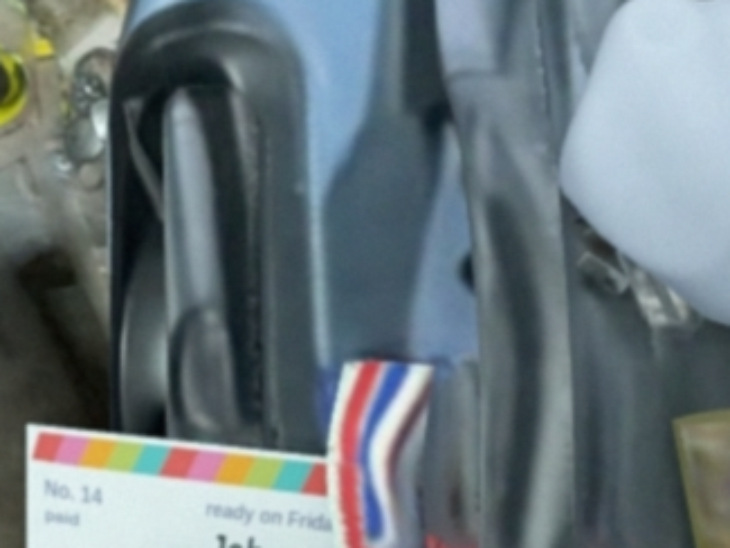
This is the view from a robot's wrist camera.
Pixel [180, 398] appears at a camera distance of 21 centimeters.
Pixel [688, 70] sits 20 centimeters from the camera.
Pixel [394, 241] appears at a camera distance of 21 centimeters.
In this image, the depth of pixel [497, 275] is roughly 19 centimeters.
Pixel [223, 412] appears at a camera distance of 21 centimeters.
Pixel [219, 403] sits 21 centimeters from the camera.
